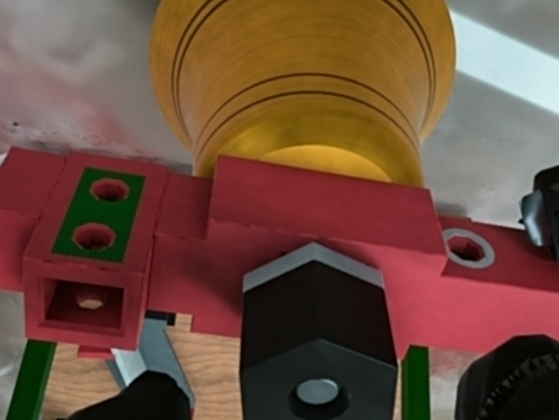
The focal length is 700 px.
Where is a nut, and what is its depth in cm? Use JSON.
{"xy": [319, 299], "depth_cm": 11.6}
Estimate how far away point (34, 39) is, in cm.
26.4
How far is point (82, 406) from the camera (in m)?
0.38
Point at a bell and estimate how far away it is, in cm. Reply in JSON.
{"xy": [322, 10], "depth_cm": 17.2}
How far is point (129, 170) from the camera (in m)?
0.14
